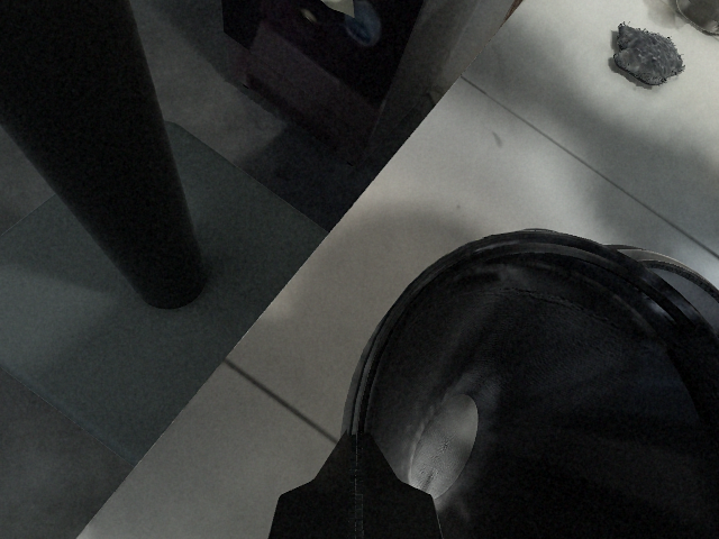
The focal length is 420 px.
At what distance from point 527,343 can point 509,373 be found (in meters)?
0.020

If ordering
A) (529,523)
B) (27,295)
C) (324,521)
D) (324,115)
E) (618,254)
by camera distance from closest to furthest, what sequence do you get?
(324,521) → (618,254) → (529,523) → (27,295) → (324,115)

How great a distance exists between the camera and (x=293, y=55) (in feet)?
3.492

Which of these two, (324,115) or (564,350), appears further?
(324,115)

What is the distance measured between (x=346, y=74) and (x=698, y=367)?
1.011 metres

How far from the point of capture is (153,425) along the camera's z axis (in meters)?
0.721

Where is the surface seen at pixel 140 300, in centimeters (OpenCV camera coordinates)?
(-40.8, 5.8, 78.8)

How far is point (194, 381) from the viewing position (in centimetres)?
76.1

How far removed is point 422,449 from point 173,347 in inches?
27.21

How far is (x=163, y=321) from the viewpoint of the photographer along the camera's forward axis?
0.784 m

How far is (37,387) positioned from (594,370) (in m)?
0.843

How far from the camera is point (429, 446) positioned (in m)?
0.193

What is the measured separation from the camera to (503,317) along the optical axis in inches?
6.53

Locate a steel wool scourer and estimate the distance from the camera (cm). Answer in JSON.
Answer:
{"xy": [663, 56], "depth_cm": 42.2}

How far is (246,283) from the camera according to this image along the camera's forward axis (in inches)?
33.31

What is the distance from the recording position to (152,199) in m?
0.465

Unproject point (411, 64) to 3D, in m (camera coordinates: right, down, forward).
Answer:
(0.125, -0.492, 1.013)

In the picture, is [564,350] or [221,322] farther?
[221,322]
